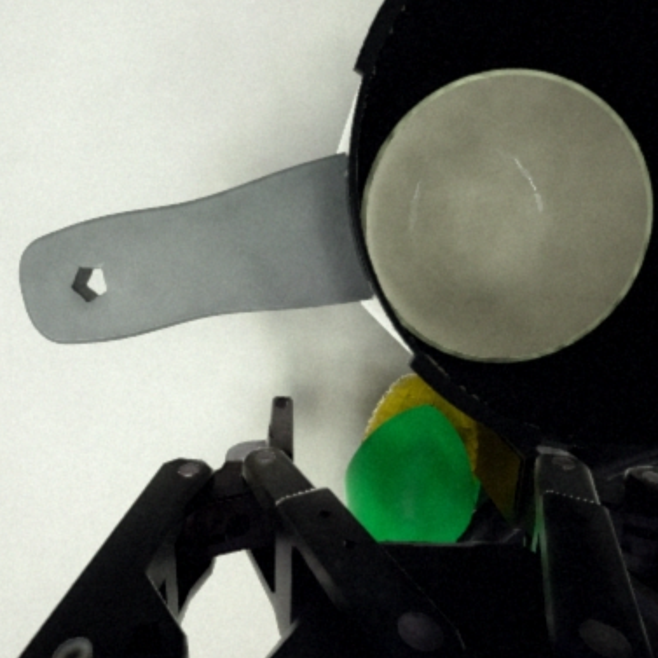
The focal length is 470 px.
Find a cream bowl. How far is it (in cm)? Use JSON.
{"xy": [472, 198], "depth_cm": 16.2}
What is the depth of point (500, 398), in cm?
11.3
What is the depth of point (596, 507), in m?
0.093
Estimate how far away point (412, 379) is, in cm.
15.1
